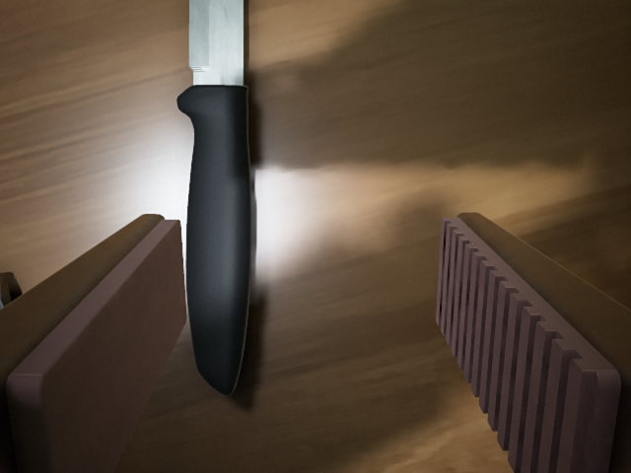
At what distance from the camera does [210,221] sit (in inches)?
8.24

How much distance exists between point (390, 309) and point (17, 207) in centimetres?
14.4

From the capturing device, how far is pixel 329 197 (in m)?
0.220

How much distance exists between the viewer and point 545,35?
211 millimetres

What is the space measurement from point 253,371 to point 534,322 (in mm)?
182

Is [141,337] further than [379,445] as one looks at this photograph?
No

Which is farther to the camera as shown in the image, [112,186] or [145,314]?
[112,186]

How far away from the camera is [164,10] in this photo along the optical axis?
0.206 meters

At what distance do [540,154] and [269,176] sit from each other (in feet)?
0.328

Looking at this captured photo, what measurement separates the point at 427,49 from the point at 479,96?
0.083 ft

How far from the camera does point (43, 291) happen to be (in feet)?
0.219

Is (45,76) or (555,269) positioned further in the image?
(45,76)

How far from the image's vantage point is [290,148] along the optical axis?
21.6 cm

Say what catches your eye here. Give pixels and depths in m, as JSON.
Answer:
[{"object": "black handled knife", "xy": [210, 239], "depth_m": 0.210}]

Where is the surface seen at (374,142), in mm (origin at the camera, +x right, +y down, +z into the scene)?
(21, -34, 217)

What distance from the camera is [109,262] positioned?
7.7 centimetres

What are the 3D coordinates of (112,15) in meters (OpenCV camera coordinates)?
(-0.070, -0.077, 0.206)

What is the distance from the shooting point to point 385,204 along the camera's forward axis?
221 mm
